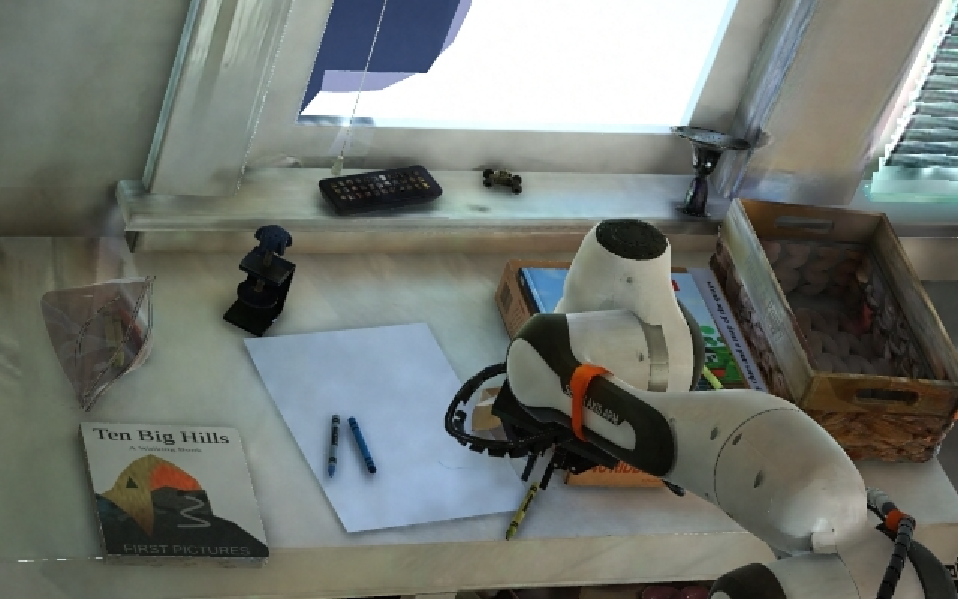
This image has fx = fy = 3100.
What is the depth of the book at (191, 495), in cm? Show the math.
Actual size ≈ 16.4 cm
Edge pixels: (90, 493), (255, 497)
Apparent size = √((255 − 90)² + (497 − 493)²) = 165 px
Distance = focal length × actual size / apparent size = 3100 × 16.4 / 165 = 308.1 cm
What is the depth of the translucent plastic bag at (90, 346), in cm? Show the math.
Actual size ≈ 10.0 cm
Edge pixels: (55, 353), (153, 335)
Apparent size = √((153 − 55)² + (353 − 335)²) = 100 px
Distance = focal length × actual size / apparent size = 3100 × 10.0 / 100 = 310.0 cm
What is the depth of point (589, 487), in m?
3.187
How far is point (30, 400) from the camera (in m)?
3.058
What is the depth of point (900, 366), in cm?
342.5
